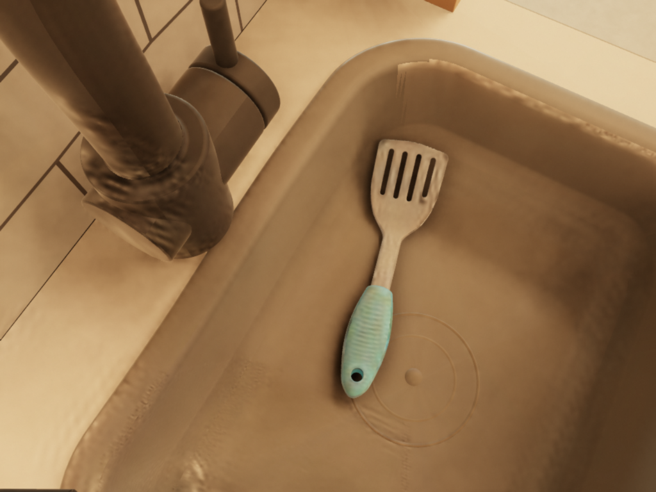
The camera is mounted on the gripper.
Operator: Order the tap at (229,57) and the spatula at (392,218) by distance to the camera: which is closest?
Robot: The tap
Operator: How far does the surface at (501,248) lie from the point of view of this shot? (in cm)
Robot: Approximately 27.9 cm
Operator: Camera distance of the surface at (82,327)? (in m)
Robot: Approximately 0.194 m
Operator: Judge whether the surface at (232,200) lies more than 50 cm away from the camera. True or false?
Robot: False
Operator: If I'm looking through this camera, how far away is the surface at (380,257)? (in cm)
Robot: Approximately 27.1 cm
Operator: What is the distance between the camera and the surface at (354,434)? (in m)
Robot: Approximately 0.247 m
